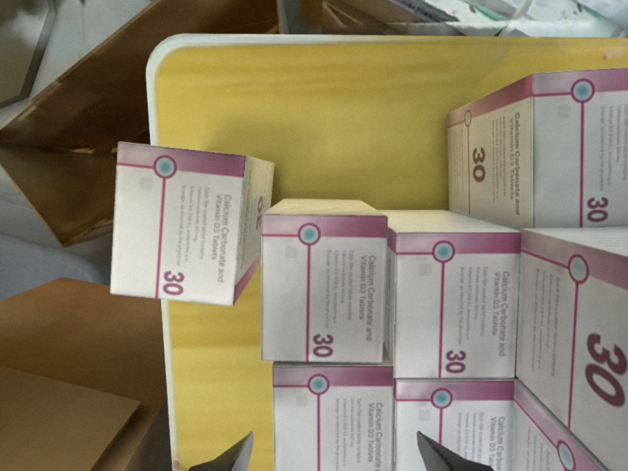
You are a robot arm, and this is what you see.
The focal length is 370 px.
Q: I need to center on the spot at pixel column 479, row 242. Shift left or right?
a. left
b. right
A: b
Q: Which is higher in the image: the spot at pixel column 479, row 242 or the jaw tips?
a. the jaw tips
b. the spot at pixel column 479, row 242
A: b
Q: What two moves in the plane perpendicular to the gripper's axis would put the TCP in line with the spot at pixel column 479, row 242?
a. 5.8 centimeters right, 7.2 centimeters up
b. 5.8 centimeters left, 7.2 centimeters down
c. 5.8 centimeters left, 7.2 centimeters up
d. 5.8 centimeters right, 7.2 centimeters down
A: a
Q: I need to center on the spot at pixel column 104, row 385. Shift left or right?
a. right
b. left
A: b
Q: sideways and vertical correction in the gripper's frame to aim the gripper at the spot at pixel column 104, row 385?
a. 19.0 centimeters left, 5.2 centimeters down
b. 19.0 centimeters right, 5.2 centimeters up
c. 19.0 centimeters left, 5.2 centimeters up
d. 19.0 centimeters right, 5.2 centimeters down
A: a
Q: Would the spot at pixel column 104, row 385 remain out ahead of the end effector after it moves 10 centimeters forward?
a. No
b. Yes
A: b
